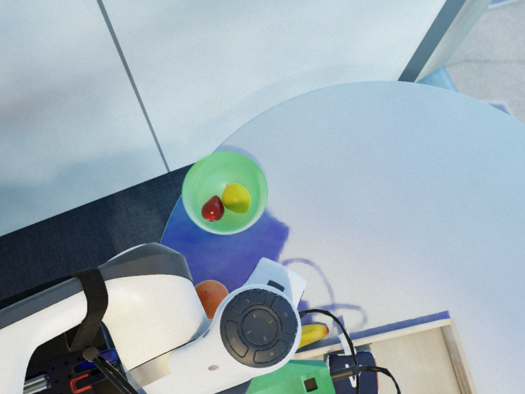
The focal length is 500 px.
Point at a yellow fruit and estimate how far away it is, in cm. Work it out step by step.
Pixel: (238, 199)
Endpoints: (236, 183), (236, 214)
Apparent size = 214 - 183 = 31 px
Physical size ~ 5.6 cm
Depth = focal length * physical size / apparent size = 500 * 5.6 / 31 = 90.3 cm
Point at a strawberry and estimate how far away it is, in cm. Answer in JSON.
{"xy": [211, 206], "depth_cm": 90.1}
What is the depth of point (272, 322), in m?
0.44
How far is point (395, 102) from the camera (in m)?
1.00
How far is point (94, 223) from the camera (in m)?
2.04
